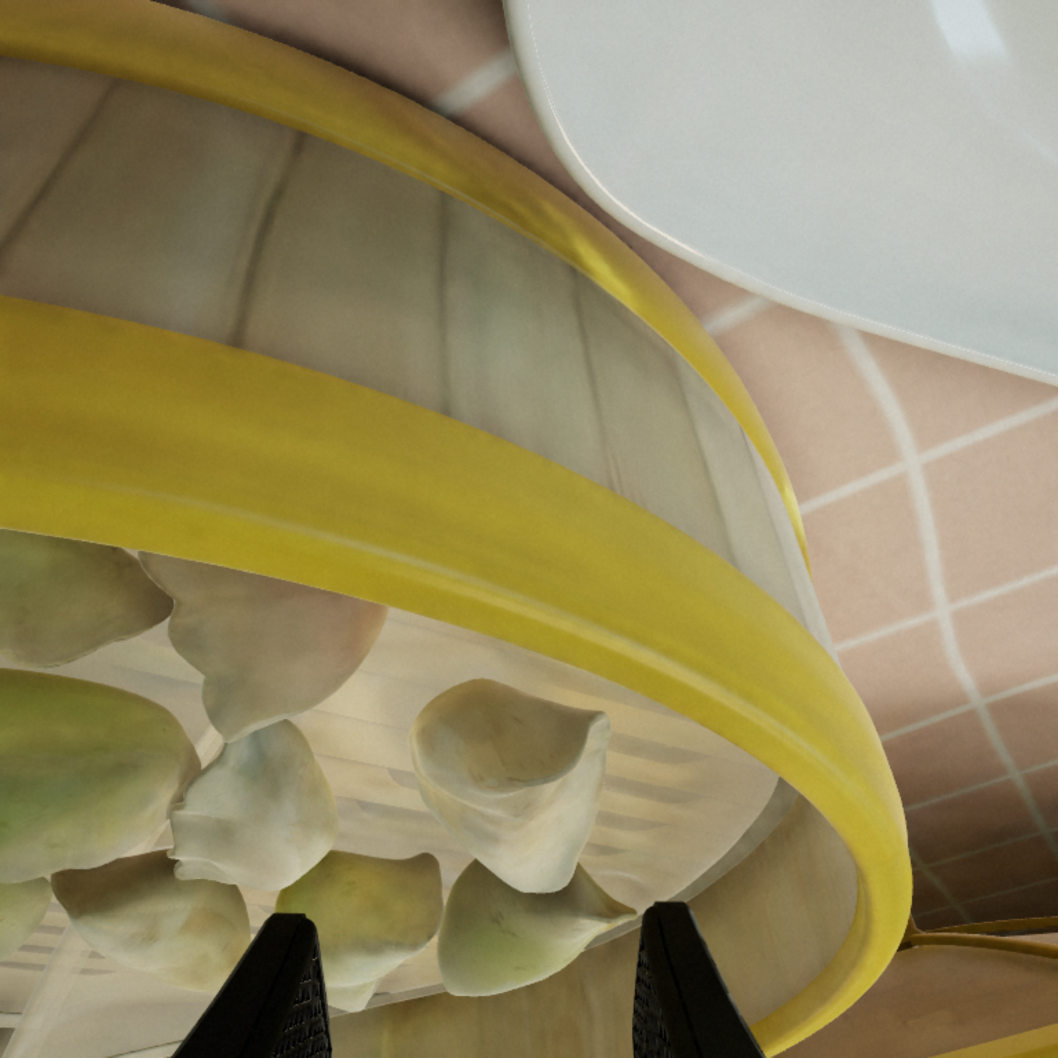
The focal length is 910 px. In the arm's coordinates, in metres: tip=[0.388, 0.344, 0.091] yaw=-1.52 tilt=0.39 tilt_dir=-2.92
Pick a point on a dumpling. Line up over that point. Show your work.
Dumpling: pixel (503, 812)
Spot straight below the gripper: (484, 820)
Gap right in the image ~ 0.004 m
Gap up in the image ~ 0.011 m
Image right, in the arm's axes = (cos(yaw), sin(yaw)) = (cos(-1.52), sin(-1.52)) = (0.051, -0.999)
Image up, in the arm's axes = (-sin(yaw), cos(yaw)) = (0.999, 0.051)
Move = gap right * image right + gap up * image up = 0.004 * (0.051, -0.999) + 0.011 * (0.999, 0.051) = (0.011, -0.003) m
Goal = tip + move = (0.388, 0.344) + (0.011, -0.003) = (0.399, 0.341) m
Distance to move = sqrt(0.011**2 + (-0.003)**2) = 0.011 m
Lined up already (within 0.02 m)? 0.011 < 0.02, so yes
